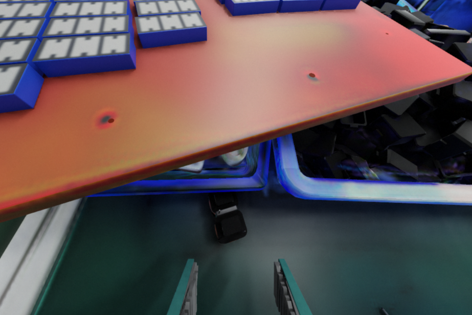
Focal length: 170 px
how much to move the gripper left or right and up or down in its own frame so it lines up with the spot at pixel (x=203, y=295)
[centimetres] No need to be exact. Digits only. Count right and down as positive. (-3, 6)
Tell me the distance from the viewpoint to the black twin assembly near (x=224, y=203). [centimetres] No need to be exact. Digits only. 17
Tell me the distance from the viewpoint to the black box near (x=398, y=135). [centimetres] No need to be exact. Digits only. 19
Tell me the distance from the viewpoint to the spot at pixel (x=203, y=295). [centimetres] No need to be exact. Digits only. 16
